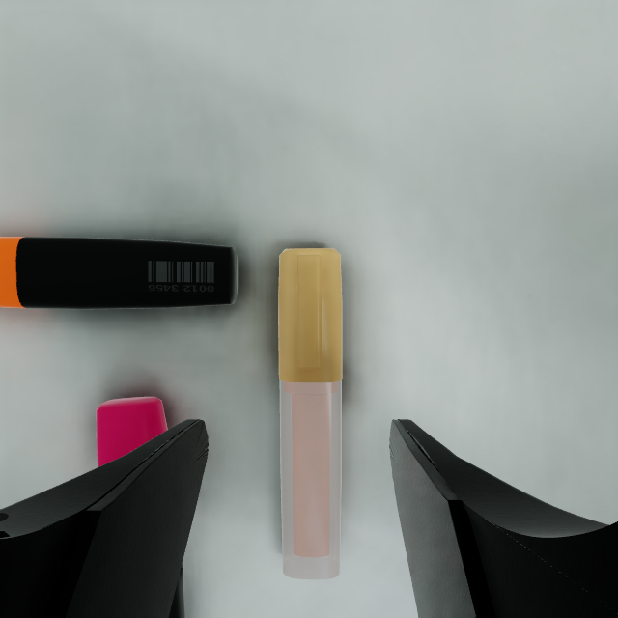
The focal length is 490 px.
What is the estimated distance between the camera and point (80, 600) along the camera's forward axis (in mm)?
73

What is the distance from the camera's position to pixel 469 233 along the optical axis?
17.3 centimetres

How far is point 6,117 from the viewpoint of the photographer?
0.179 metres

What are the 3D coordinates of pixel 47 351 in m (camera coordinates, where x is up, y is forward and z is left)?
(-0.016, 0.184, 0.098)

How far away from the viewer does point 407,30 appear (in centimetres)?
17.0

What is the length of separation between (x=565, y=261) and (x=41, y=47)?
203mm

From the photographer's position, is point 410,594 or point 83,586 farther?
point 410,594

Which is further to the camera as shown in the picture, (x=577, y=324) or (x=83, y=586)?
(x=577, y=324)

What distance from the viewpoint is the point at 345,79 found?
6.76 inches

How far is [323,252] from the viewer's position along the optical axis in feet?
0.530

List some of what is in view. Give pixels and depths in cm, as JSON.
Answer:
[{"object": "yellow-capped highlighter", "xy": [306, 423], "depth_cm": 16.5}, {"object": "orange-capped black highlighter", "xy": [48, 260], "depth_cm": 16.5}]

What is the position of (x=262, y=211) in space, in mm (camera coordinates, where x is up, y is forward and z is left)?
(35, 176, 17)

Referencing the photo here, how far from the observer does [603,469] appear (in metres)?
0.176

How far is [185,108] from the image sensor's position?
6.90 inches

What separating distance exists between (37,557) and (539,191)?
17.4cm

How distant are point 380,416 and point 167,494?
0.089 meters

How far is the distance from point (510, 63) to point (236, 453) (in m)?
0.170

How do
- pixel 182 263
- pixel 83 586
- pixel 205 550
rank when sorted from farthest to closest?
pixel 205 550 > pixel 182 263 > pixel 83 586
